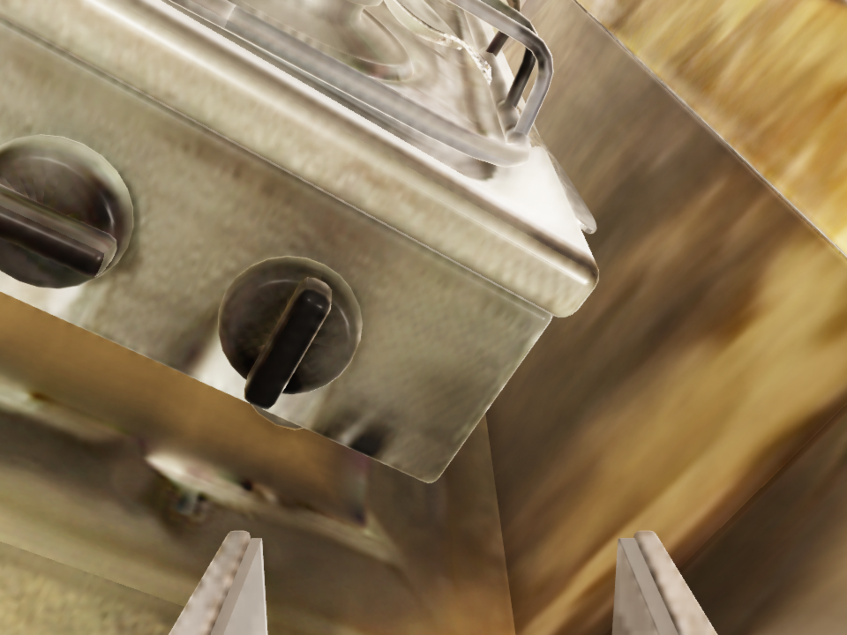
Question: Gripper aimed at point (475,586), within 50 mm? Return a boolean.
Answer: false

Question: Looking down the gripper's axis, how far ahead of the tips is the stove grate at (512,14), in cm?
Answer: Estimated 16.0 cm.

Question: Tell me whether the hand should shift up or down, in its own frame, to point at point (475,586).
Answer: The gripper should go down.

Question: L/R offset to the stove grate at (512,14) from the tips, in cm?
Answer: Best guess: 2.5 cm right.

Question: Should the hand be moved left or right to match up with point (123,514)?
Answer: Easy: left.

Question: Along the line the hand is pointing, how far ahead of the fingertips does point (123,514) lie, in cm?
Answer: 6.7 cm forward.

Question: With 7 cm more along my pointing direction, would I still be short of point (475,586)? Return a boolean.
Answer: true

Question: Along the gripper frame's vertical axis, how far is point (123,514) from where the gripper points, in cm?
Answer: You'd move 1.7 cm down.

